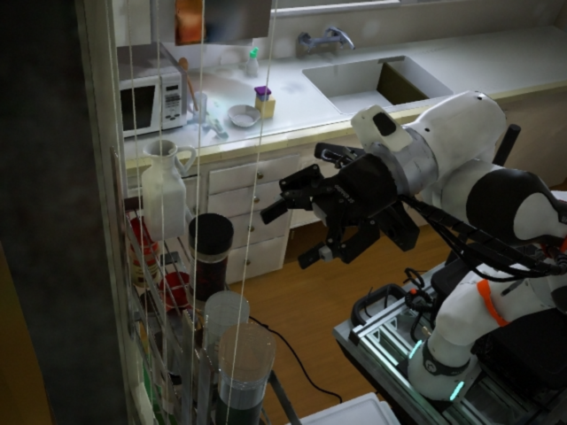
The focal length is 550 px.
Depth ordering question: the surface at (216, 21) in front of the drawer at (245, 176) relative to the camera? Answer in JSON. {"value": true}
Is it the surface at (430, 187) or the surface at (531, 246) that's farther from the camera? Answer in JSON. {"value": "surface at (531, 246)"}
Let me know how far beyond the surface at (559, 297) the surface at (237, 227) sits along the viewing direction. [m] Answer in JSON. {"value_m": 1.58}
